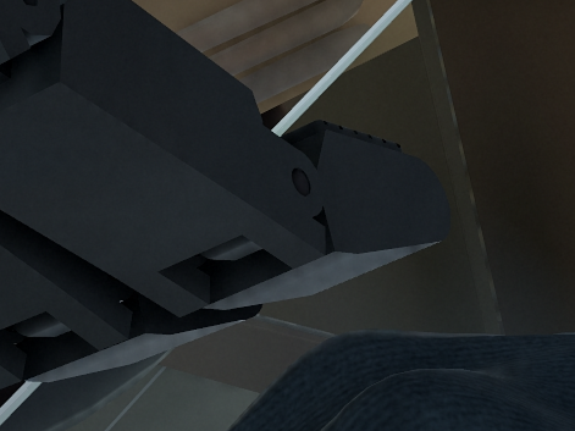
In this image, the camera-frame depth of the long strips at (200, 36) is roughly 1371 millimeters.
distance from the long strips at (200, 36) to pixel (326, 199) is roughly 997 millimeters
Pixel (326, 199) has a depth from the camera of 379 millimeters.
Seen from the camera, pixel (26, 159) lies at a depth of 352 millimeters.
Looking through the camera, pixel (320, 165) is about 381 millimeters away.
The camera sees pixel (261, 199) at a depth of 365 millimeters.
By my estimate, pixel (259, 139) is 369 millimeters from the camera.
